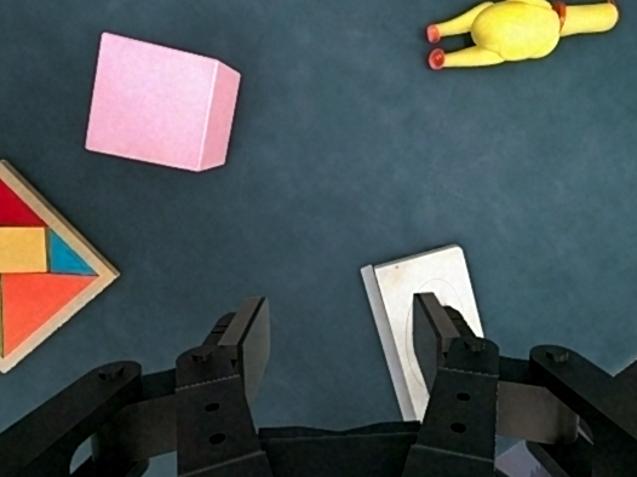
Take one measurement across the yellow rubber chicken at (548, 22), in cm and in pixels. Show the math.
Physical span ≈ 14.4 cm
Endpoints: (430, 40), (618, 13)
Apparent span = √((618 − 430)² + (40 − 13)²) = 190 px
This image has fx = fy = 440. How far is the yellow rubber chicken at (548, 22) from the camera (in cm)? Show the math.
Depth = focal length × physical span / apparent span = 440 × 14.4 / 190 = 33.3 cm
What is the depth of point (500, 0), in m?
0.345
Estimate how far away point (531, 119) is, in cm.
36.1
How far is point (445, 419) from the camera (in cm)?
7.5
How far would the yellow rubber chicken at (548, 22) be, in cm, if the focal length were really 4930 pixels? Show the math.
Depth = focal length × physical span / apparent span = 4930 × 14.4 / 190 = 373.6 cm
